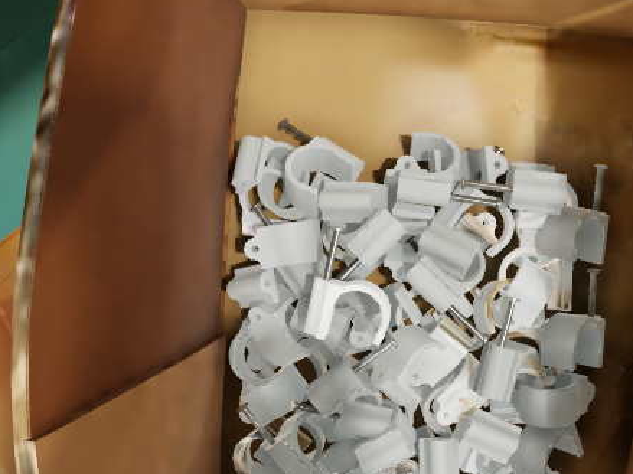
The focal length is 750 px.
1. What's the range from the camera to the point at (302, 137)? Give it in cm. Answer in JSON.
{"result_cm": 23.2}
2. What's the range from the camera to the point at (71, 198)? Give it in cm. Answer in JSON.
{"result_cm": 13.8}
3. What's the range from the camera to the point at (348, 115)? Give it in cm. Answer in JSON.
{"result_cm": 23.7}
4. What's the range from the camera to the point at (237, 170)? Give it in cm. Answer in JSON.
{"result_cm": 22.1}
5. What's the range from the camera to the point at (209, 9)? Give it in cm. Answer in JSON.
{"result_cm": 20.0}
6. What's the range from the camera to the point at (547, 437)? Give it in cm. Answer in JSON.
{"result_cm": 20.9}
